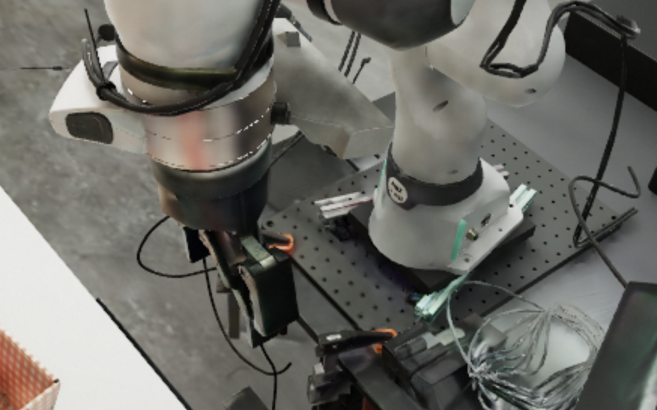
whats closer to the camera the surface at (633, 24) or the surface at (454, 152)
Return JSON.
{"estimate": "surface at (633, 24)"}
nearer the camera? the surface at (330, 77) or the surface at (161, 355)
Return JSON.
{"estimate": "surface at (330, 77)"}
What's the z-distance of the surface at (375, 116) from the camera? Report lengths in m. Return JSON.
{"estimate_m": 0.546}
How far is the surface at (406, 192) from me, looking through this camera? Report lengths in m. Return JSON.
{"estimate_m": 1.119}
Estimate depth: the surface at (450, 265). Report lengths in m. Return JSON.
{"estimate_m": 1.178}
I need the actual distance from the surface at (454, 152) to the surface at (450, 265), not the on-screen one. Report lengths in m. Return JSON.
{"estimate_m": 0.183}
